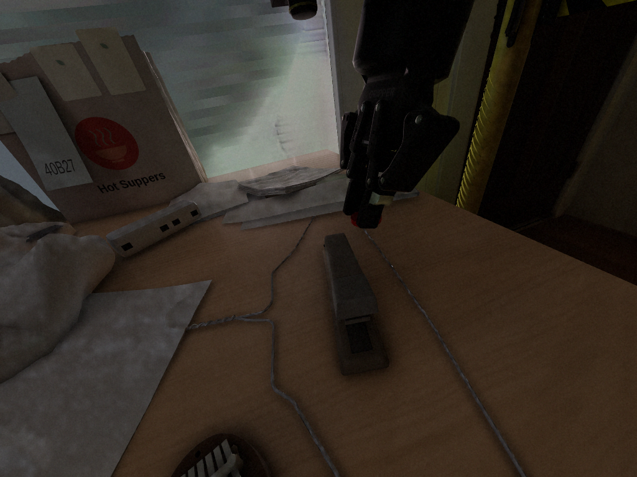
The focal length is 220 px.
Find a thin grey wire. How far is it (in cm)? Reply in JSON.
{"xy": [334, 471], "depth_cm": 11.1}
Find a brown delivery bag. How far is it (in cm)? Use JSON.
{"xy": [103, 128], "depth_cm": 40.9}
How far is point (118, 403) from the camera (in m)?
0.154
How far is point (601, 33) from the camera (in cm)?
89.1
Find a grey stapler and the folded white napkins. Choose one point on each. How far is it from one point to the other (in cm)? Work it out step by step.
Grey stapler: at (349, 306), depth: about 13.1 cm
Folded white napkins: at (295, 174), depth: about 49.6 cm
Gap across the image: about 19.7 cm
Depth gap = 49.6 - 13.1 = 36.5 cm
Distance = sqrt(gap across the image^2 + depth gap^2) = sqrt(19.7^2 + 36.5^2) = 41.5 cm
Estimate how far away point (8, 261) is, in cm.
25.2
